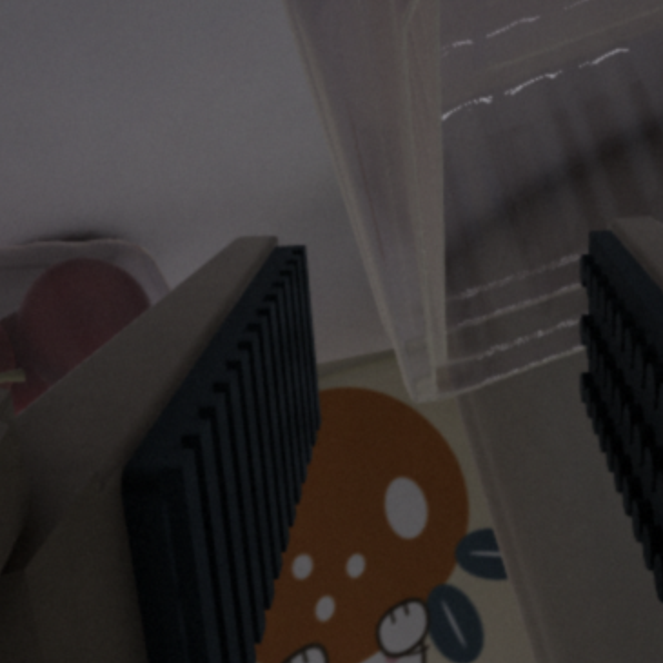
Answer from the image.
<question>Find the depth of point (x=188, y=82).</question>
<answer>approximately 18.3 cm</answer>
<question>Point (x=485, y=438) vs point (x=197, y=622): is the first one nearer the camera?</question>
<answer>no</answer>
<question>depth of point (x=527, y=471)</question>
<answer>approximately 31.5 cm</answer>
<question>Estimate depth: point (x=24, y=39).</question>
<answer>approximately 15.6 cm</answer>
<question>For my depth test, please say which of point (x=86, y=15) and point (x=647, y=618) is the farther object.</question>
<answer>point (x=647, y=618)</answer>
